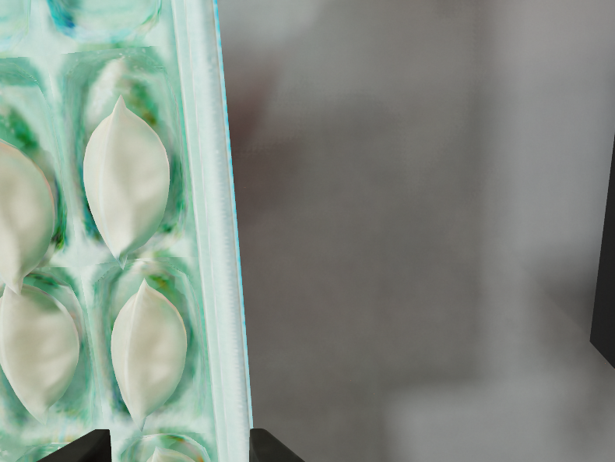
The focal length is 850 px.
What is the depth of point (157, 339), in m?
0.26
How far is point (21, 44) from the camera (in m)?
0.24
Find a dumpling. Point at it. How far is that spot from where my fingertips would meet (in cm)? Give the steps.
Where the fingertips would meet: pixel (180, 461), depth ≈ 15.7 cm
Dumpling: pixel (30, 347), depth ≈ 26.1 cm
Ahead = object depth - fingertip depth = 26.1 - 15.7 = 10.4 cm
Right of the fingertips ≈ -5.1 cm
Down from the fingertips ≈ -0.9 cm
Total distance = sqrt(ahead^2 + right^2 + down^2) = sqrt(10.4^2 + (-5.1)^2 + (-0.9)^2) = 11.6 cm
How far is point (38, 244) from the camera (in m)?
0.25
